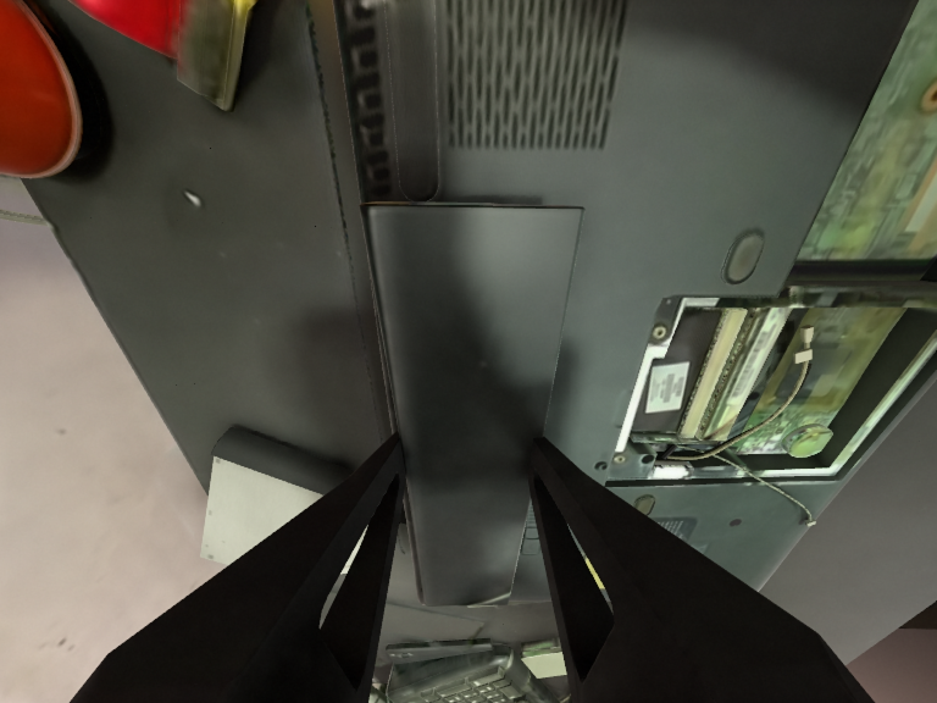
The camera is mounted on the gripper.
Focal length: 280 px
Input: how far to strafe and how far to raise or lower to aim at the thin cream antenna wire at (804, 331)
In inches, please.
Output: Right 5.2 inches, up 1.5 inches.
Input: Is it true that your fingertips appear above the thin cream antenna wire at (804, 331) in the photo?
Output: No.
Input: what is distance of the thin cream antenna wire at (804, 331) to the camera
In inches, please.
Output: 4.2 inches.
